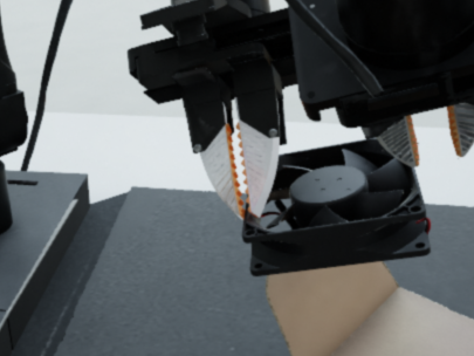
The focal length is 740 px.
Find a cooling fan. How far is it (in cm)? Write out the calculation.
Position in the image: (335, 200)
Edges: (244, 216), (421, 194)
Apparent size = √((421 − 244)² + (216 − 194)²) = 178 px
Real size ≈ 9.3 cm
Distance = focal length × real size / apparent size = 740 × 9.3 / 178 = 38.7 cm
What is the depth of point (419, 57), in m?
0.288
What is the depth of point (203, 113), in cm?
41.6
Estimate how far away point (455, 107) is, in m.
0.344
